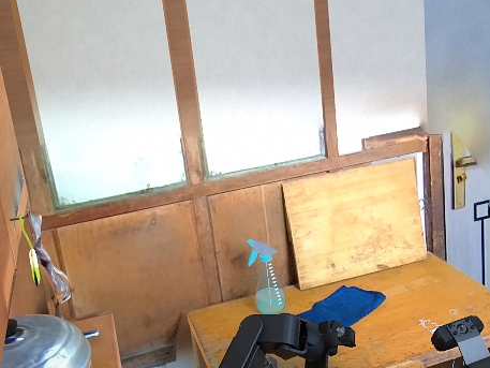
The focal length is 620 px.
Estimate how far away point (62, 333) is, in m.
1.282
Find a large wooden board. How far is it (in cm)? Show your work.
Pixel: (346, 209)
Edge pixels: (345, 170), (365, 273)
Size in the image = √((365 − 345)² + (273 − 170)²) = 105 px
True size ≈ 29.9 cm
Depth = focal length × true size ÷ size in the image = 620 × 29.9 ÷ 105 = 176.6 cm
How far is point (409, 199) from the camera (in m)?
1.795
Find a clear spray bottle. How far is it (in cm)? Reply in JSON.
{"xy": [270, 282], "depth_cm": 158.8}
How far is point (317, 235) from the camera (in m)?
1.718
